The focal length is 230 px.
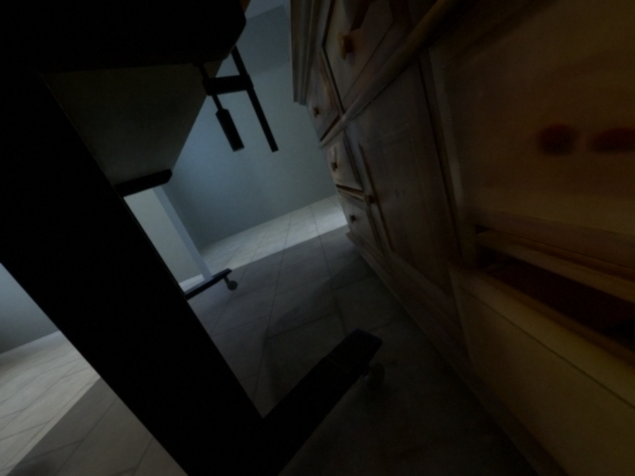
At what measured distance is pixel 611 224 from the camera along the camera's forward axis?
0.13 metres

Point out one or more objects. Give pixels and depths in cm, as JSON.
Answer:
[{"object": "drawer", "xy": [340, 162], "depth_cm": 84.2}, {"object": "wooden cabinet", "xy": [403, 200], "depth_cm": 46.6}]

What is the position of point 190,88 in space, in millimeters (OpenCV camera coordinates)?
(-266, -313, 488)

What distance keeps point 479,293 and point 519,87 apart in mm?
187

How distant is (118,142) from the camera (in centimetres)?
61.5

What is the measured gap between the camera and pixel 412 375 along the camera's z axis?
0.53 metres

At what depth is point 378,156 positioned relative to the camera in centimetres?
50.4

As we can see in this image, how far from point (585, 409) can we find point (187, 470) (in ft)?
1.35

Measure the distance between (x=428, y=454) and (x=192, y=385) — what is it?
1.329 ft

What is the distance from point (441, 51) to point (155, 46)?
29.9 cm

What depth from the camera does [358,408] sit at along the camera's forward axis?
0.51 metres

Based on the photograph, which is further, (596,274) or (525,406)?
(525,406)

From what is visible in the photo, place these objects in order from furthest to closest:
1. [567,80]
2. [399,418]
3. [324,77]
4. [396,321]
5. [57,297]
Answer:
1. [396,321]
2. [324,77]
3. [399,418]
4. [57,297]
5. [567,80]

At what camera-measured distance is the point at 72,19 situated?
220mm

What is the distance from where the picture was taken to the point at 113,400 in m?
0.87

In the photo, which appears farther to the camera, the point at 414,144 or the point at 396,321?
the point at 396,321

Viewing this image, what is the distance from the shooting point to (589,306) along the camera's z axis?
29.6 centimetres

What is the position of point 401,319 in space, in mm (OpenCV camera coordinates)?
(253, 246, 705)
